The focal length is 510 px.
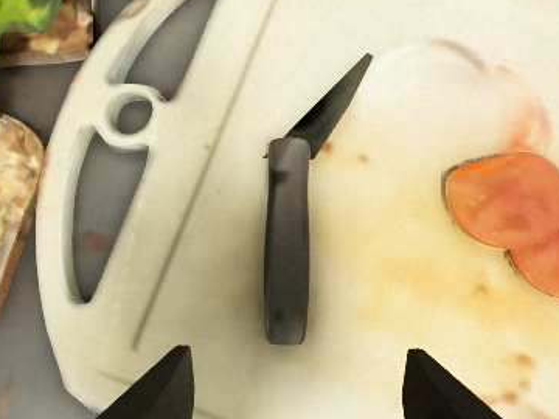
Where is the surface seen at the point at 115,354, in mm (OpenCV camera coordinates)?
(-76, 67, 237)

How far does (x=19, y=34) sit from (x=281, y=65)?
0.139 m

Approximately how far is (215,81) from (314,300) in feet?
0.397

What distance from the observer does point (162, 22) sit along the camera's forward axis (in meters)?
0.282

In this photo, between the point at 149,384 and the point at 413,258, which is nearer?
the point at 149,384

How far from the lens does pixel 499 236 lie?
0.234 m

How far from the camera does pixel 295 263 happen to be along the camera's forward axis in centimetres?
22.8

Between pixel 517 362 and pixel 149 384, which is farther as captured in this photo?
pixel 517 362

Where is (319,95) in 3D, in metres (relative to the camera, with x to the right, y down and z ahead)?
(0.020, -0.058, 0.260)

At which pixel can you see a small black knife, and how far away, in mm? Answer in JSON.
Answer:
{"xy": [284, 312], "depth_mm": 224}

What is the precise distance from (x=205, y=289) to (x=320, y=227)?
0.203 feet

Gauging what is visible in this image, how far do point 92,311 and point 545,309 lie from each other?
0.692 ft

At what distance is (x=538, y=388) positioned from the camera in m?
0.230

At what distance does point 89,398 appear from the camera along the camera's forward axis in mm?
234

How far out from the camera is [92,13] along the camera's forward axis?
27.2cm

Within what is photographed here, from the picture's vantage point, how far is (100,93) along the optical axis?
26.3 centimetres

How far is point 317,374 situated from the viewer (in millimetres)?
233

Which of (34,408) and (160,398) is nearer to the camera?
(160,398)
